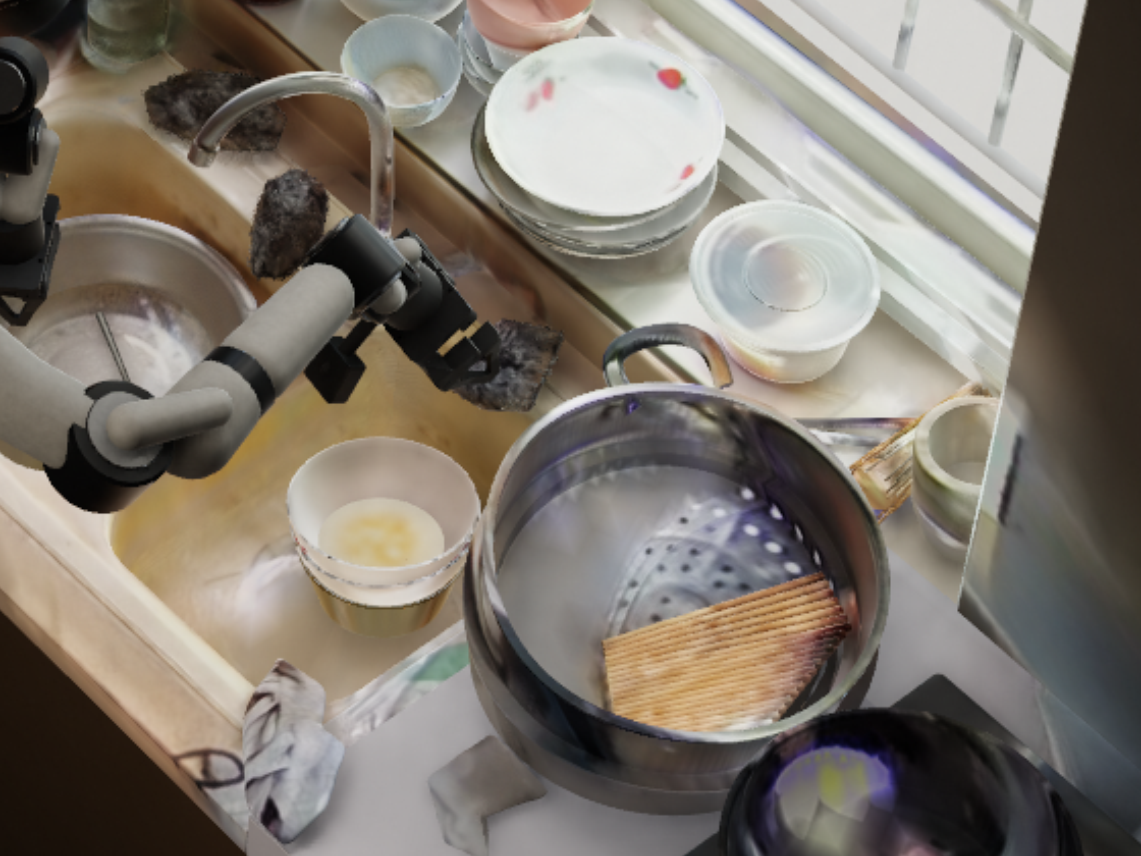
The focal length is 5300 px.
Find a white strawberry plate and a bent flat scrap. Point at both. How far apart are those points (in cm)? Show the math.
White strawberry plate: at (598, 141), depth ≈ 455.3 cm
Bent flat scrap: at (496, 783), depth ≈ 423.2 cm
Difference in the image plane ≈ 53.2 cm
Depth difference = 455.3 - 423.2 = 32.1 cm
Distance = √(difference in the image plane² + depth difference²) = √(53.2² + 32.1²) = 62.1 cm
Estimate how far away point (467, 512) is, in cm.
448.9
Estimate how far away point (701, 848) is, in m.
4.15
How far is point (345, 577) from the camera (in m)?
4.43
